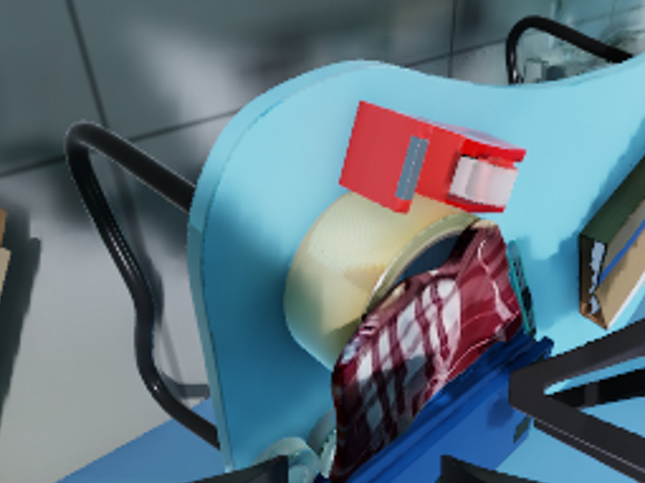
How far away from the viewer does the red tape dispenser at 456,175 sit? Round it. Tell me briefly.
In camera coordinates, the red tape dispenser at 456,175 has a depth of 9 inches.

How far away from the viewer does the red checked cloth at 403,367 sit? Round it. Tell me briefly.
In camera coordinates, the red checked cloth at 403,367 has a depth of 9 inches.

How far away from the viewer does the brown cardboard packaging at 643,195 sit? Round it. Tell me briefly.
In camera coordinates, the brown cardboard packaging at 643,195 has a depth of 17 inches.

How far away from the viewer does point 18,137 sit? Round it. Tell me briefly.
In camera coordinates, point 18,137 has a depth of 15 inches.

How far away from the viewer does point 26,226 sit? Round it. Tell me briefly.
In camera coordinates, point 26,226 has a depth of 16 inches.

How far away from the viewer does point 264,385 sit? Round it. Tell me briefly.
In camera coordinates, point 264,385 has a depth of 10 inches.

